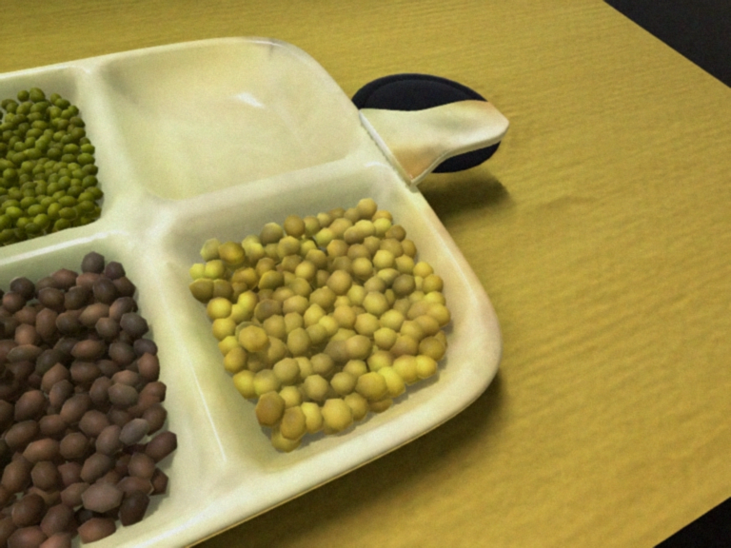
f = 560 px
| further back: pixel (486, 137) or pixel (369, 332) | pixel (486, 137) |
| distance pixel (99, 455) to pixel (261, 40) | 15.1 cm |
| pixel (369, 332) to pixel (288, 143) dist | 8.9 cm |
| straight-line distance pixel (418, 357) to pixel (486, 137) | 7.6 cm |
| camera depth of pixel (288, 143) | 19.5 cm |
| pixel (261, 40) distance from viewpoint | 20.3 cm |
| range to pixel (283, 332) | 13.4 cm |
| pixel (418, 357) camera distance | 13.1 cm |
